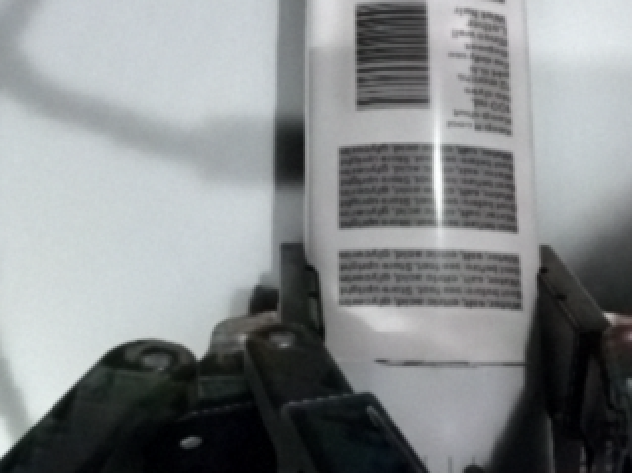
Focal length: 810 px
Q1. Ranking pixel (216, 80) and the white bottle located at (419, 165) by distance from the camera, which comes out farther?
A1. pixel (216, 80)

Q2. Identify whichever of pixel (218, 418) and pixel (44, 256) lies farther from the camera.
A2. pixel (44, 256)

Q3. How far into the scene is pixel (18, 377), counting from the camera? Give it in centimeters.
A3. 17.0

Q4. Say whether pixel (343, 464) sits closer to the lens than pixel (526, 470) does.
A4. Yes

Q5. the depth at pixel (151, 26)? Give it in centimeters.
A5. 18.4

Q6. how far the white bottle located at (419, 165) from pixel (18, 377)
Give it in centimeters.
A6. 9.4

